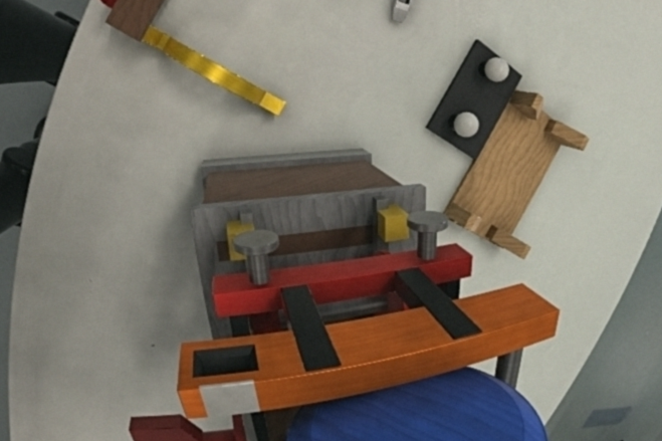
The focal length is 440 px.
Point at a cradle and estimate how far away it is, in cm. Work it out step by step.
Position in the image: (519, 119)
Edge pixels: (457, 224), (532, 92)
Span in pixels = √((532 − 457)² + (224 − 92)²) = 152 px
Actual span ≈ 11.7 cm
Depth = focal length × actual span ÷ span in pixels = 440 × 11.7 ÷ 152 = 33.9 cm
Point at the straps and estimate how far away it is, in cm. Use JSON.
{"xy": [127, 11], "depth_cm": 20.5}
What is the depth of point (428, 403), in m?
0.10
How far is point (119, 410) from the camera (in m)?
0.28
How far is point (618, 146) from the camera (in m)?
0.41
